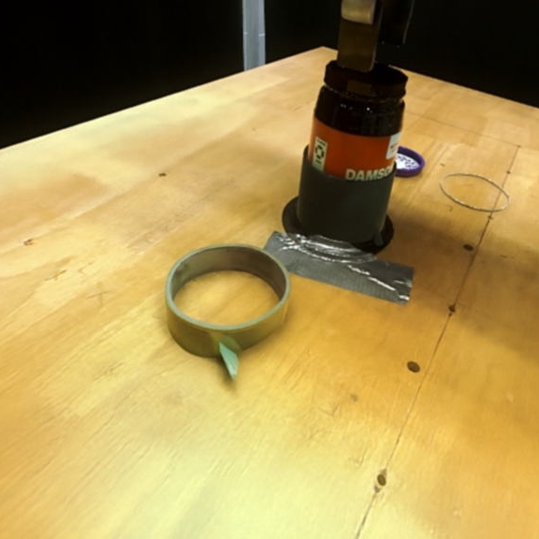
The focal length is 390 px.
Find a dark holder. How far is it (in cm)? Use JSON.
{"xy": [344, 215], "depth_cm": 32.0}
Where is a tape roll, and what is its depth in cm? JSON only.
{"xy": [214, 340], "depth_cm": 23.6}
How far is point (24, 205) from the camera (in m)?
0.335
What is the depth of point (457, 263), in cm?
35.2
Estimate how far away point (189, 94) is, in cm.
56.0
